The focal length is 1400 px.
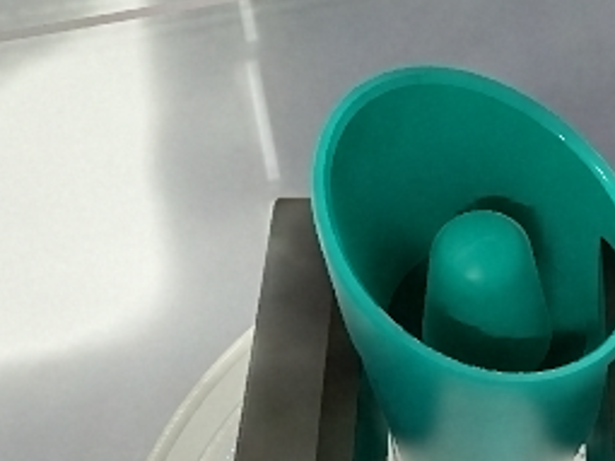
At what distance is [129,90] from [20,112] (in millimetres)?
22

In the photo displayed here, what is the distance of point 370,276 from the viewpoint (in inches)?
3.85

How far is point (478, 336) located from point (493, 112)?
0.01 meters

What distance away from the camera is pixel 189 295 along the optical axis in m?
0.28

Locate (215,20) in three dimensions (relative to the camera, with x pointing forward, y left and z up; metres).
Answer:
(0.299, 0.019, 0.044)

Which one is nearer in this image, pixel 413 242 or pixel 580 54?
pixel 413 242

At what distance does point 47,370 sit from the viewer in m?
0.28

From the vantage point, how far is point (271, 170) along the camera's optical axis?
0.29 meters

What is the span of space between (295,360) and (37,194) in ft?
0.67

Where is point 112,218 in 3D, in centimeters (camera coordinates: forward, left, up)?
(28.8, 3.9, 0.2)

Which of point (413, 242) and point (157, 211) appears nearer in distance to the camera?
point (413, 242)

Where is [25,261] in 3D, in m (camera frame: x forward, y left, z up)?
(0.286, 0.055, -0.006)

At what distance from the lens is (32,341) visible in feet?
0.92

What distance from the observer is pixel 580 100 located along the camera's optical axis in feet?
0.93

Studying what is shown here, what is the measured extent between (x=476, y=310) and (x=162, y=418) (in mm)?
189

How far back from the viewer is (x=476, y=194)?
101mm

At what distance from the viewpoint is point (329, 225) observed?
3.32 inches

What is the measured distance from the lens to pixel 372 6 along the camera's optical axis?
296 mm

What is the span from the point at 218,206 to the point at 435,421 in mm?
197
